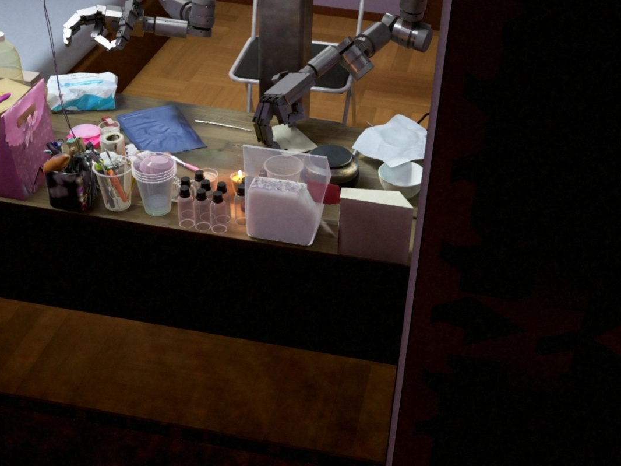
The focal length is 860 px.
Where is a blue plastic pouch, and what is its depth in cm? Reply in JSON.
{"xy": [175, 128], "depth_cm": 232.4}
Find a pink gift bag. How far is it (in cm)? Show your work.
Position in the image: (17, 128)
Opposite edges: (21, 200), (31, 87)
Span in the image = sqrt((31 - 21)^2 + (200 - 87)^2) = 113 px
Real span ≈ 26.6 cm
Distance = focal length * real span / span in the image = 860 * 26.6 / 113 = 202.4 cm
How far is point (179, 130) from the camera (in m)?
2.32
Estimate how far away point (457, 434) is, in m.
1.43
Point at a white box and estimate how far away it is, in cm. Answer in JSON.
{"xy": [374, 235], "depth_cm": 190.2}
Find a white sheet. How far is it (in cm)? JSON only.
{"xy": [397, 141], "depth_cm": 224.5}
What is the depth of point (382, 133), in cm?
225.8
